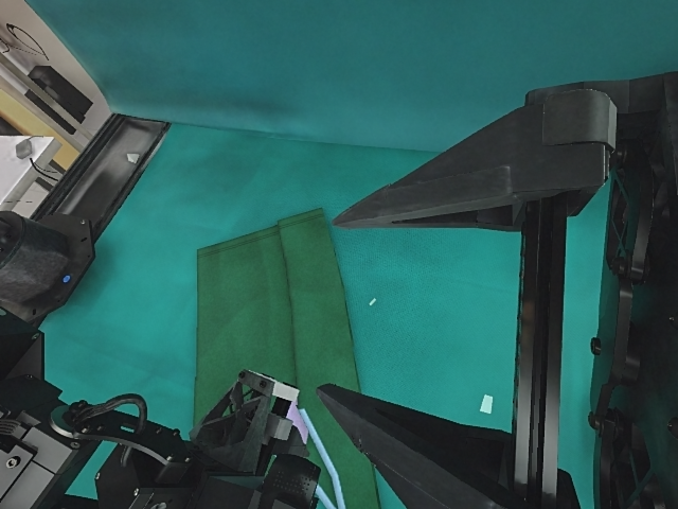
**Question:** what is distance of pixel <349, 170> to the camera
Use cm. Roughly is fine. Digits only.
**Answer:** 57

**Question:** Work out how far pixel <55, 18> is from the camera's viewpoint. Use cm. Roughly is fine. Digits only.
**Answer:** 57

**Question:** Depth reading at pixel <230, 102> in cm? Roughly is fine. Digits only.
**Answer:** 62

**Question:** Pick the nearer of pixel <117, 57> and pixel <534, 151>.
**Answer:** pixel <534, 151>

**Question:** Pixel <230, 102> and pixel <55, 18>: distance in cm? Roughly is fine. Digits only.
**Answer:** 33

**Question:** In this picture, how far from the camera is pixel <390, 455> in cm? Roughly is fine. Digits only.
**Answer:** 10

